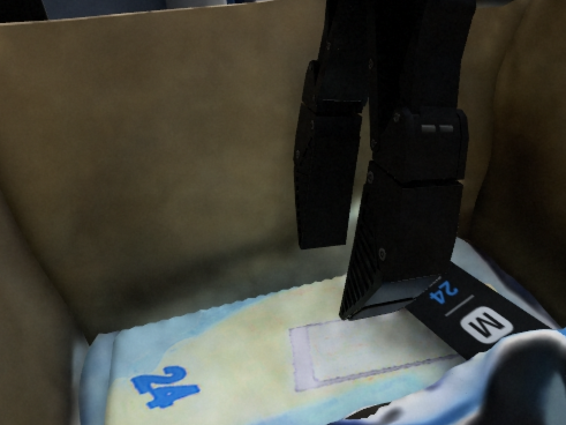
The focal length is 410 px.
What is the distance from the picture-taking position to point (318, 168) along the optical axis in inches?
8.16

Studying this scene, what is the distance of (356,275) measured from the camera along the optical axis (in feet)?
0.54

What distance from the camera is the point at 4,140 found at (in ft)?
0.73

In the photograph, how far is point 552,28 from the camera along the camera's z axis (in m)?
0.23

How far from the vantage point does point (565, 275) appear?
0.812 feet

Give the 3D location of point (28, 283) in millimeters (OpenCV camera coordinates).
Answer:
(-130, 37, 237)

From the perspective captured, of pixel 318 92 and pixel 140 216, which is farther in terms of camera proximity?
pixel 140 216

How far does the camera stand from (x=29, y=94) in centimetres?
21.7

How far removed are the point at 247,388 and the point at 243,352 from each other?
24 mm

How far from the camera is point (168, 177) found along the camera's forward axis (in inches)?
9.98

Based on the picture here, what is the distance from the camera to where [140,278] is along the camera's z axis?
0.28 meters

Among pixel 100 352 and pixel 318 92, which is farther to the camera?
pixel 100 352

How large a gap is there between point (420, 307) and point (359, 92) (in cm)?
11.9

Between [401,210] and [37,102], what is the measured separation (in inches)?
7.34

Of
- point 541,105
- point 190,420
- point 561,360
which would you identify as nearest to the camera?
point 561,360

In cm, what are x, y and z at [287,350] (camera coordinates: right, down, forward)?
(0.4, 8.0, 24.2)

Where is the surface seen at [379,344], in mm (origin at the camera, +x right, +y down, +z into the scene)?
(58, 78, 238)

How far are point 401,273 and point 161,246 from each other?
0.18 metres

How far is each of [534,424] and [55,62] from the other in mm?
261

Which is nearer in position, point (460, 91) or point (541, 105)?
point (541, 105)

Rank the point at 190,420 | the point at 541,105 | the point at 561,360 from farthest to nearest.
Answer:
1. the point at 541,105
2. the point at 190,420
3. the point at 561,360

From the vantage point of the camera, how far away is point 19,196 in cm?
23.7

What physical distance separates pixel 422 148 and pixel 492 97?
0.600 ft
